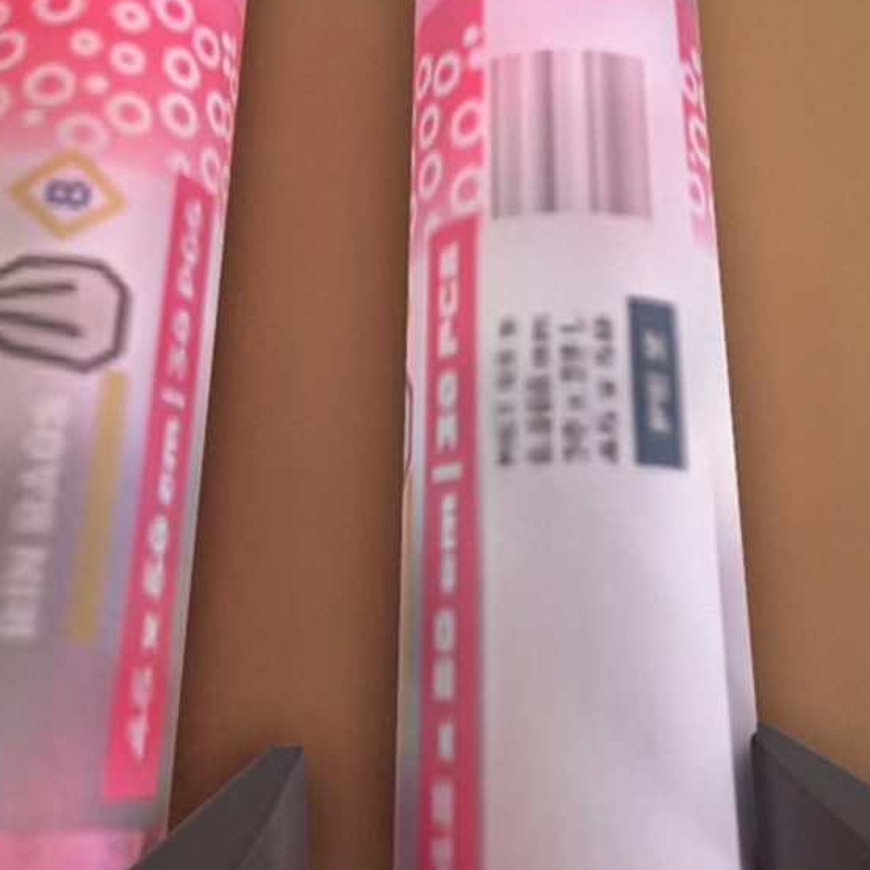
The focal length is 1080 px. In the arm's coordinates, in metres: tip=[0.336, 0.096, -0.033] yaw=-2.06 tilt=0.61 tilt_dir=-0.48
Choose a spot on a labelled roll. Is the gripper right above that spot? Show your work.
Labelled roll: pixel (600, 334)
Going straight down, the gripper lands at: (509, 794)
Offset right in the picture ≈ 0.007 m
Offset up in the picture ≈ 0.036 m
Picture right, in the arm's axes = (cos(yaw), sin(yaw)) = (cos(-2.06), sin(-2.06)) = (-0.470, -0.883)
Picture up, in the arm's axes = (-sin(yaw), cos(yaw)) = (0.883, -0.470)
Move = offset right × picture right + offset up × picture up = 0.007 × (-0.470, -0.883) + 0.036 × (0.883, -0.470) = (0.028, -0.023) m
Goal = tip + move = (0.336, 0.096) + (0.028, -0.023) = (0.364, 0.073) m
Length of the move = √(0.028² + (-0.023)²) = 0.036 m
Lined up (within 0.02 m)? 0.036 ≥ 0.02, so no
